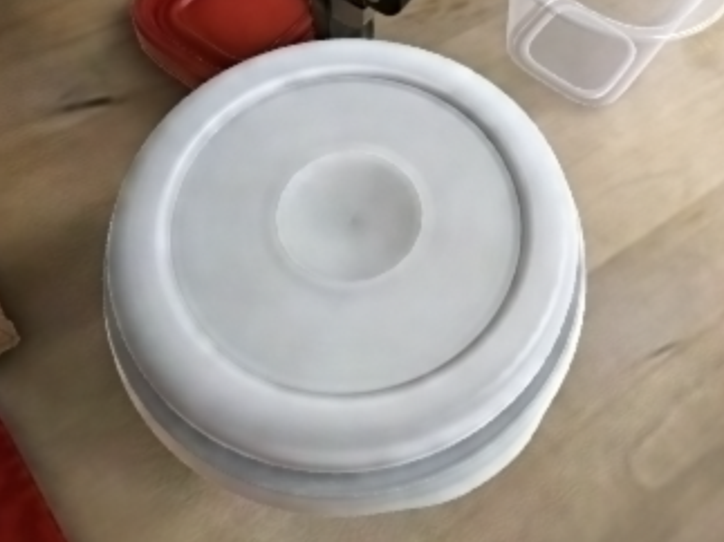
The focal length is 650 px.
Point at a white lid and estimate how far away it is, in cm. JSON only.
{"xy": [317, 359], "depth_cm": 10.2}
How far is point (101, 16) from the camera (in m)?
0.234
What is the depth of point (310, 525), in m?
0.163
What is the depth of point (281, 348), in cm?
10.2
